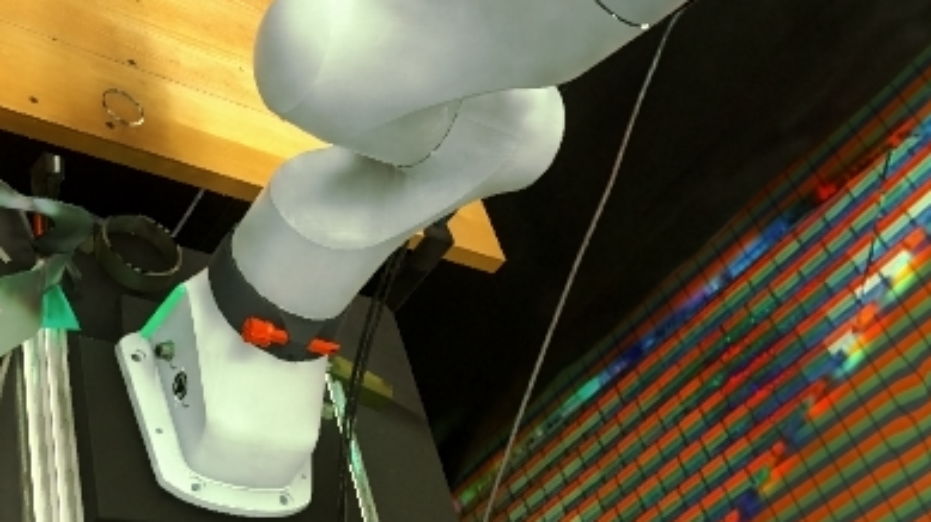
Q1. How wide should I open the fingers to get around the tape roll near 101,243?
A1. 85 millimetres

Q2. What depth does the camera see the tape roll near 101,243 at?
A2. 1053 millimetres

